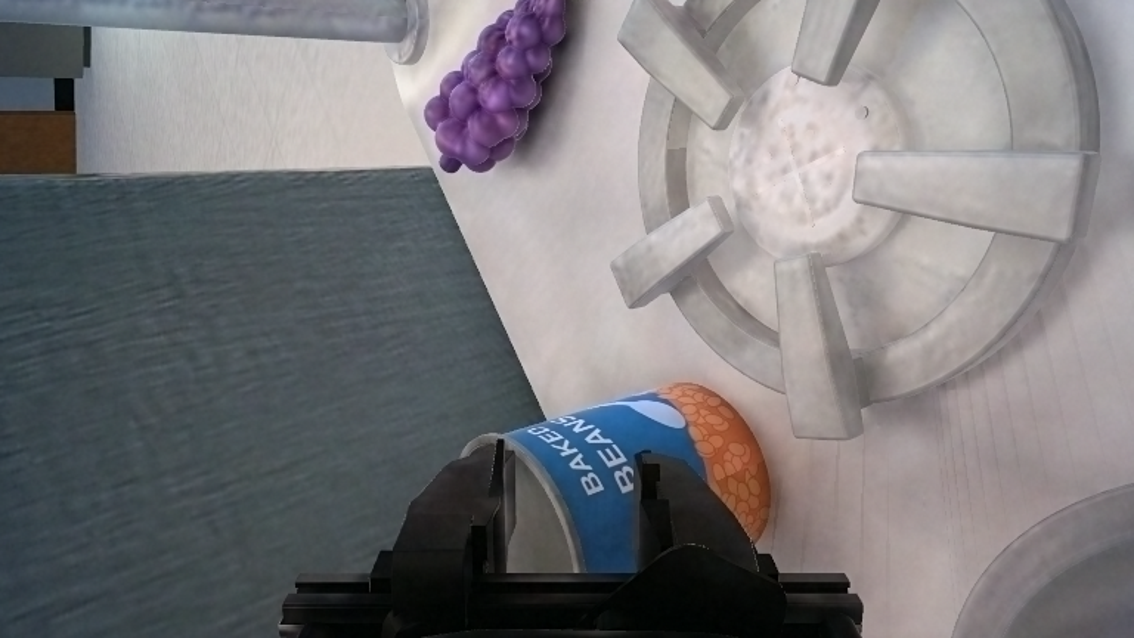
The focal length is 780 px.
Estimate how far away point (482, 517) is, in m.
0.140
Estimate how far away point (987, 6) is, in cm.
16.4
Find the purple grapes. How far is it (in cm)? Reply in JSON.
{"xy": [479, 104], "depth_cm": 28.8}
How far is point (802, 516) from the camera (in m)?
0.237
